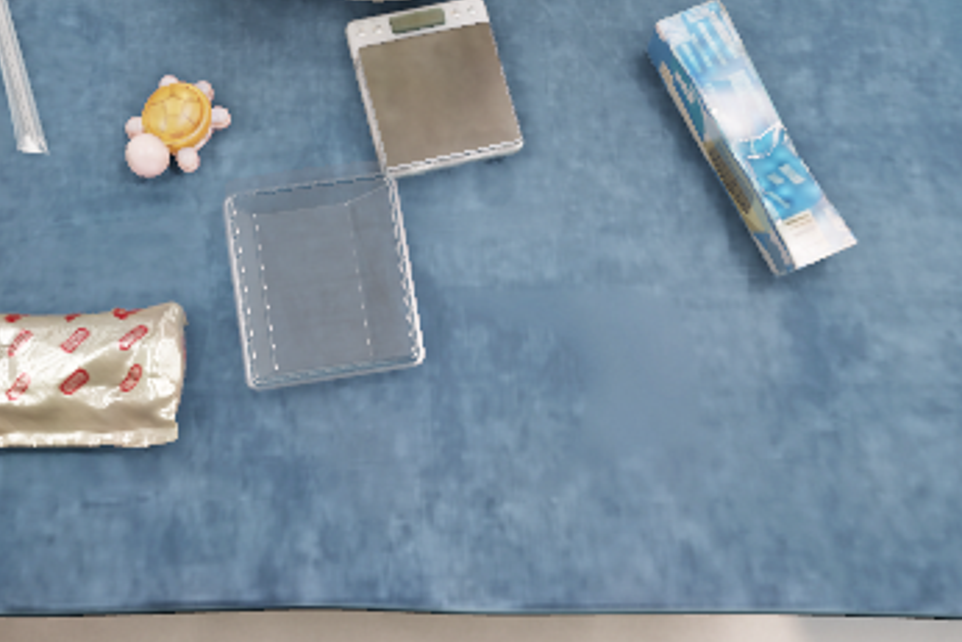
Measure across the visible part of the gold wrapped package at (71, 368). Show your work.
Physical size ≈ 8.6 cm
Edge pixels: (71, 314), (73, 444)
Apparent size = √((73 - 71)² + (444 - 314)²) = 130 px
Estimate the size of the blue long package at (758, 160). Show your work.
Physical size ≈ 20.1 cm
Edge pixels: (675, 14), (816, 261)
Apparent size = √((816 - 675)² + (261 - 14)²) = 284 px
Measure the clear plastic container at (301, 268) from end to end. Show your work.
Physical size ≈ 15.2 cm
Edge pixels: (303, 167), (336, 377)
Apparent size = √((336 - 303)² + (377 - 167)²) = 213 px
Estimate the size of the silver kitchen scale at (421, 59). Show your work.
Physical size ≈ 10.2 cm
Edge pixels: (364, 104), (503, 69)
Apparent size = √((503 - 364)² + (104 - 69)²) = 143 px
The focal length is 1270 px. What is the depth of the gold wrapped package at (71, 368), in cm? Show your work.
Depth = focal length · physical size / apparent size = 1270 · 8.6 / 130 = 84.0 cm
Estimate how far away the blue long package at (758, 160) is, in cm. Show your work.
Depth = focal length · physical size / apparent size = 1270 · 20.1 / 284 = 89.9 cm
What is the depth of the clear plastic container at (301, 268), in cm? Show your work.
Depth = focal length · physical size / apparent size = 1270 · 15.2 / 213 = 90.6 cm
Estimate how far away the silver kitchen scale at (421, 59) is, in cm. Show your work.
Depth = focal length · physical size / apparent size = 1270 · 10.2 / 143 = 90.6 cm
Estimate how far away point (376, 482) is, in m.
0.859
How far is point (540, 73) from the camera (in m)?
0.933
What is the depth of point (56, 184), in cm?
89.7
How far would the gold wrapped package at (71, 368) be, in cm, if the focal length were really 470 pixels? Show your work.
Depth = focal length · physical size / apparent size = 470 · 8.6 / 130 = 31.1 cm
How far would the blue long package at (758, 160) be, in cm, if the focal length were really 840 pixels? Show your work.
Depth = focal length · physical size / apparent size = 840 · 20.1 / 284 = 59.5 cm
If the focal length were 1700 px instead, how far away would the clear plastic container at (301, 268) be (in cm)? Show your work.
Depth = focal length · physical size / apparent size = 1700 · 15.2 / 213 = 121.3 cm
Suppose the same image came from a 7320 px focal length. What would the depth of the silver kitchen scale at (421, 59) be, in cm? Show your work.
Depth = focal length · physical size / apparent size = 7320 · 10.2 / 143 = 522.1 cm
